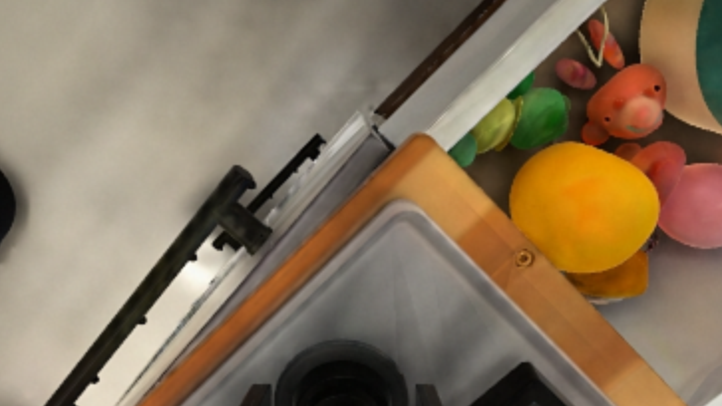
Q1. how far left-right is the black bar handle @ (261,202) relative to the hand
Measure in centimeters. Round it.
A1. left: 11 centimetres

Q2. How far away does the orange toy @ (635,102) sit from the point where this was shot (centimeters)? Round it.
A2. about 21 centimetres

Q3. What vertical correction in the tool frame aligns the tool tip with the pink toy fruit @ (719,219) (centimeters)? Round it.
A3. up: 6 centimetres

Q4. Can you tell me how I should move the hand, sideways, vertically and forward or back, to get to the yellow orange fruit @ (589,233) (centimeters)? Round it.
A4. right: 10 centimetres, up: 6 centimetres, forward: 3 centimetres

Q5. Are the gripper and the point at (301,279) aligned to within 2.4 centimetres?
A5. nope

